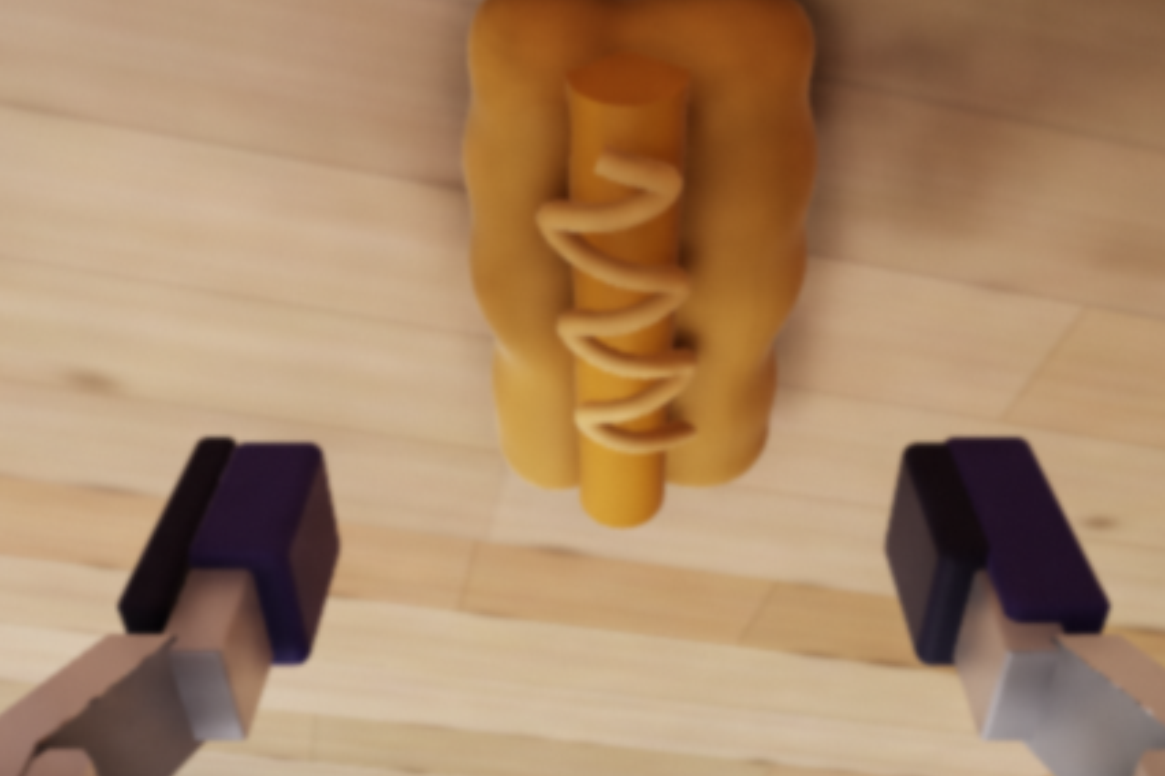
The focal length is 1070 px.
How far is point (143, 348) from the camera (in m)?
0.201
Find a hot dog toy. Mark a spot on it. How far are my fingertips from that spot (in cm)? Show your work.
Where the fingertips would meet: at (612, 493), depth ≈ 15.1 cm
Hot dog toy: at (578, 277), depth ≈ 15.6 cm
Forward = object depth - fingertip depth = 15.6 - 15.1 = 0.5 cm
Right of the fingertips ≈ -0.5 cm
Down from the fingertips ≈ -3.0 cm
Straight-line distance = √(forward² + right² + down²) = √(0.5² + (-0.5)² + (-3.0)²) = 3.1 cm
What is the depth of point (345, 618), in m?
0.269
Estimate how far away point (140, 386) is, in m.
0.208
